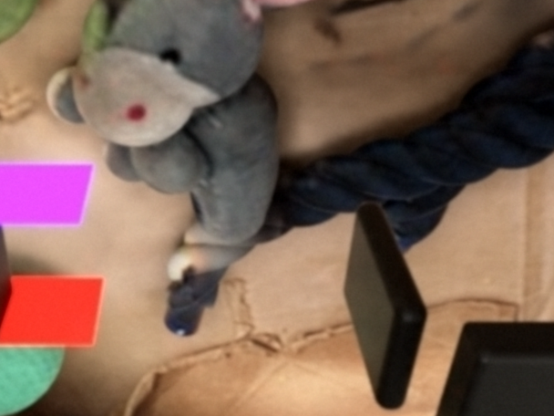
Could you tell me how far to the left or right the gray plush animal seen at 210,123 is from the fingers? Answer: Right: 0.7 cm
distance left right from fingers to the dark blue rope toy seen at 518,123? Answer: Right: 8.2 cm
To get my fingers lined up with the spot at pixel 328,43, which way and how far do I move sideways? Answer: Right: 3.8 cm
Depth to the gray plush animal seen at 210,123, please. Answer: 15.7 cm
